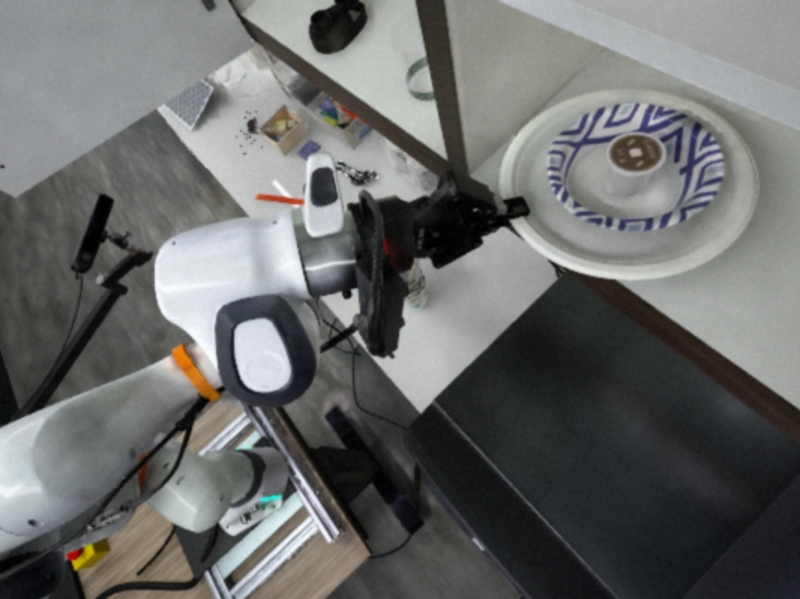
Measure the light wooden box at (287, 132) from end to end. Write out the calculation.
Real size ≈ 15.4 cm
Edges: (270, 115), (298, 143)
Size in pixels = √((298 - 270)² + (143 - 115)²) = 40 px
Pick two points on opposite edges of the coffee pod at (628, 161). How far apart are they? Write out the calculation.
Real size ≈ 4.8 cm
Edges: (608, 144), (648, 179)
Size in pixels = √((648 - 608)² + (179 - 144)²) = 53 px
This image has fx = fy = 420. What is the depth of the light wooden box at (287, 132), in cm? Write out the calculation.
Depth = focal length · real size / size in pixels = 420 · 15.4 / 40 = 161.7 cm
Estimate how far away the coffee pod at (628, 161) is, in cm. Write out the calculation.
Depth = focal length · real size / size in pixels = 420 · 4.8 / 53 = 38.0 cm
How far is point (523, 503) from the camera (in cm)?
57.2
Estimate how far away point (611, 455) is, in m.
0.562
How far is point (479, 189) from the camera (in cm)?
38.4
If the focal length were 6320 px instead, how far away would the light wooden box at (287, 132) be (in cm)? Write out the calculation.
Depth = focal length · real size / size in pixels = 6320 · 15.4 / 40 = 2433.2 cm
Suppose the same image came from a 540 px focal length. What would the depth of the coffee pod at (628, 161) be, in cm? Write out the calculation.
Depth = focal length · real size / size in pixels = 540 · 4.8 / 53 = 48.9 cm
